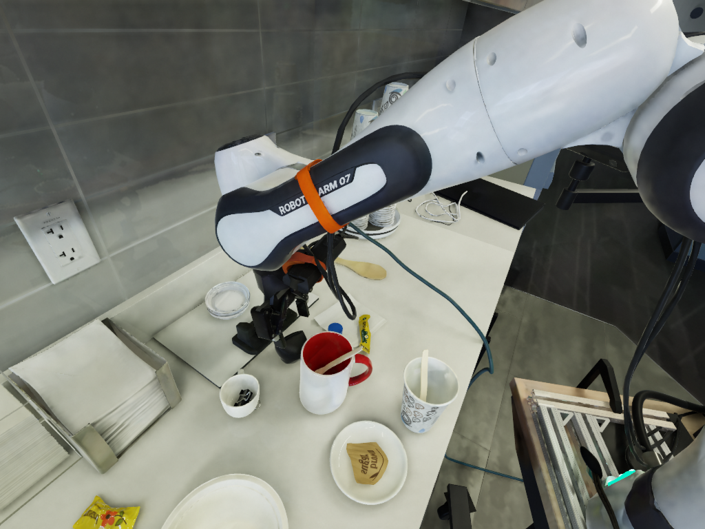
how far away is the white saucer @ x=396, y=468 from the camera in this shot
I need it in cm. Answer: Around 52.2 cm.
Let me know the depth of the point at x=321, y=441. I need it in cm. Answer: Around 55.5 cm.
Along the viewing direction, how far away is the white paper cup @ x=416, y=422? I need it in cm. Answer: Around 55.4 cm.
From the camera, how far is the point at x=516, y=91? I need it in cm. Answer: Around 23.5 cm.
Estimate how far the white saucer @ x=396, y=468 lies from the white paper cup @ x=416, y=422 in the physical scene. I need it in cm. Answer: Around 7.3 cm.
